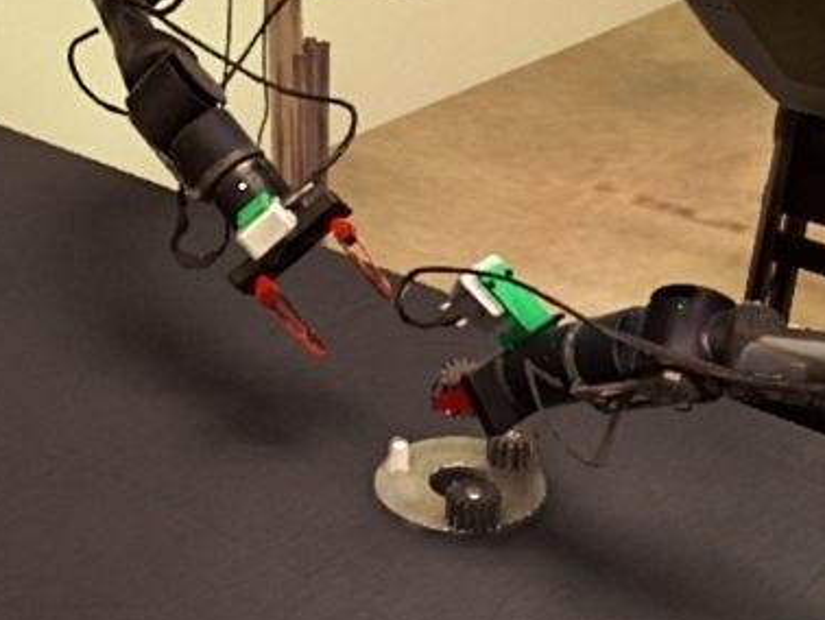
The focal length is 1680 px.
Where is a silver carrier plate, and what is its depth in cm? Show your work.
Position in the image: (402, 474)
Edges: (375, 487), (545, 487)
Span in the image = 545 - 375 = 170 px
True span: about 13.5 cm
Depth = focal length * true span / span in the image = 1680 * 13.5 / 170 = 133.4 cm
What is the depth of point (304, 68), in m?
2.41
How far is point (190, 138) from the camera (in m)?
1.33
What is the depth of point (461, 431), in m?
1.43
